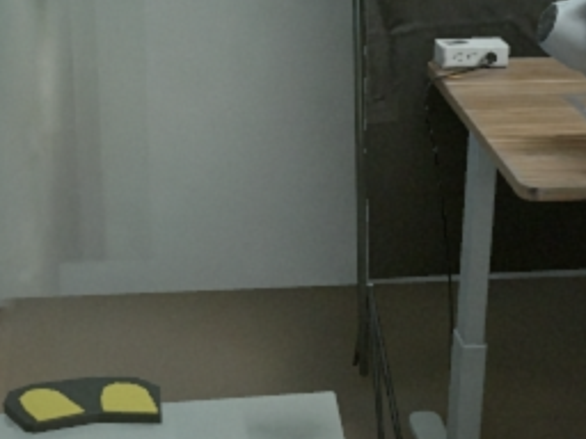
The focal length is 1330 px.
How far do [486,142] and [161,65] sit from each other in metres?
1.355

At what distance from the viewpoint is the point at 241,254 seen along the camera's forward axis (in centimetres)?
373.2

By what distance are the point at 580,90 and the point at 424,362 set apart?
101.6 centimetres

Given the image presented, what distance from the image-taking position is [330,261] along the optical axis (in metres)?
3.776

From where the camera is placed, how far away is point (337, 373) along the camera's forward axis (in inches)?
131.38

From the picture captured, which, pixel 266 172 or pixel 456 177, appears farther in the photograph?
pixel 266 172

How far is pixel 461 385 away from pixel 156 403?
61.9 centimetres

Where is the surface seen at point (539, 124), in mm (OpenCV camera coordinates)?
(445, -172, 2430)

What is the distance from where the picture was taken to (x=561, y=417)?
3.170 meters

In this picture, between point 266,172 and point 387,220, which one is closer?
point 387,220

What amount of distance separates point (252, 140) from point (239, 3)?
0.384 m

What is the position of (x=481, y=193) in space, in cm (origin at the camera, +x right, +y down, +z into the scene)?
(35.7, -5.0, 253.9)

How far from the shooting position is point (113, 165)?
357.9 centimetres

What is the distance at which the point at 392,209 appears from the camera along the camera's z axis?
9.579 feet

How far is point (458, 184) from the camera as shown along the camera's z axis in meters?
2.928

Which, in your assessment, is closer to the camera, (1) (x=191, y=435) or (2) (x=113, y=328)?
(1) (x=191, y=435)

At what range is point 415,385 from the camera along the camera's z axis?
3293 millimetres
